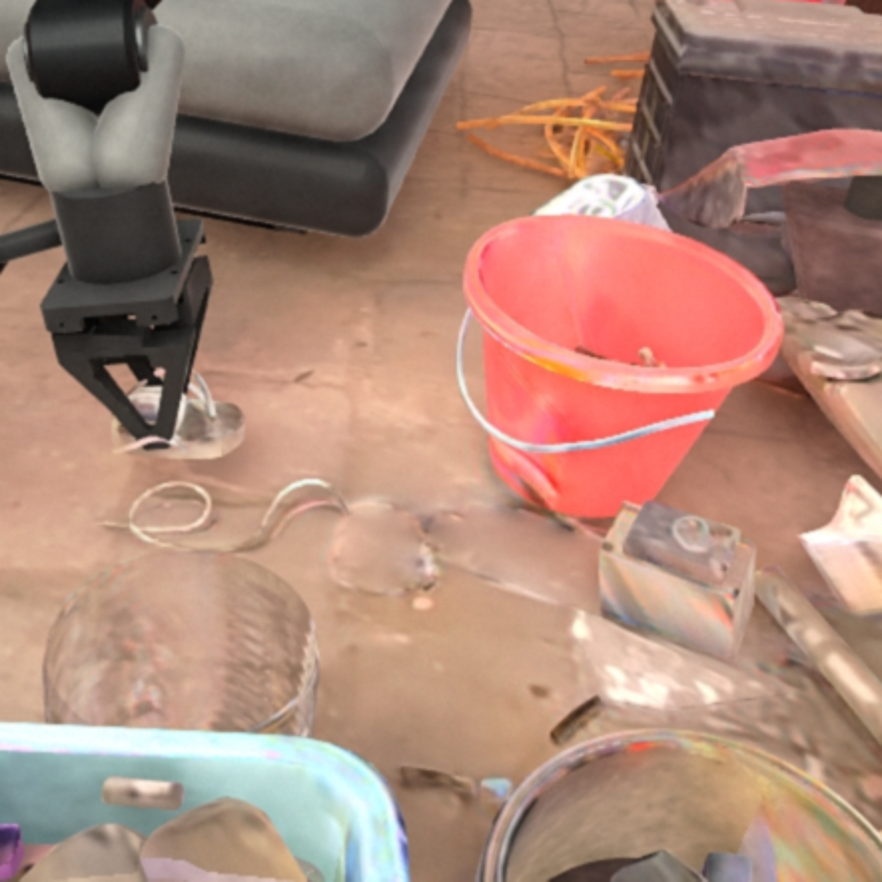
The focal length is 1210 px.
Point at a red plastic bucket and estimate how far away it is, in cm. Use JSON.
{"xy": [605, 284], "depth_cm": 77.5}
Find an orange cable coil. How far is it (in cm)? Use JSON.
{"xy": [617, 104], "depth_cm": 120.9}
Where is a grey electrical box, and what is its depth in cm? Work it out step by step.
Location: (651, 567)
Edges: (657, 634), (697, 514)
Span in pixels = √((697 − 657)² + (634 − 514)²) = 126 px
Physical span ≈ 6.8 cm
Distance = focal length × physical span ÷ span in pixels = 1210 × 6.8 ÷ 126 = 65.3 cm
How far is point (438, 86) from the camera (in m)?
1.061
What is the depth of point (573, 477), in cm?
69.0
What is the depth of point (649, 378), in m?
0.615
